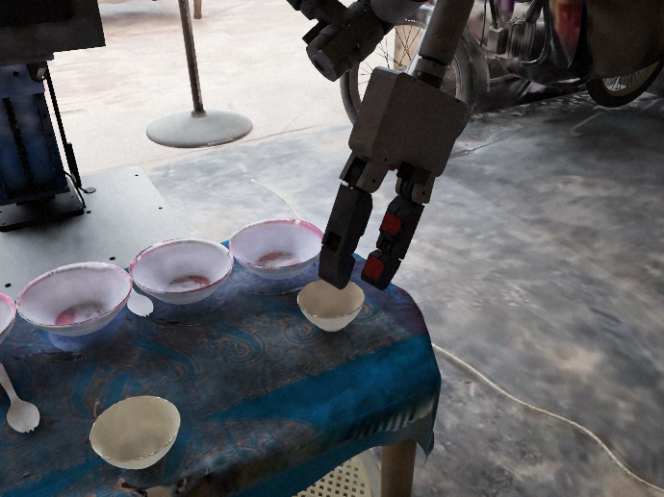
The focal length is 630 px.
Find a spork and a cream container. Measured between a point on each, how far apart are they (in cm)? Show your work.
Spork: pixel (16, 417), depth ≈ 77.3 cm
Cream container: pixel (112, 436), depth ≈ 72.0 cm
Offset across the image ≈ 13.7 cm
Depth offset = 77.3 - 72.0 = 5.3 cm
Total distance = √(offset across the image² + depth offset²) = √(13.7² + 5.3²) = 14.7 cm
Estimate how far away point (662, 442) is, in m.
1.36
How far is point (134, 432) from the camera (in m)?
0.74
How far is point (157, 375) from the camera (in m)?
0.84
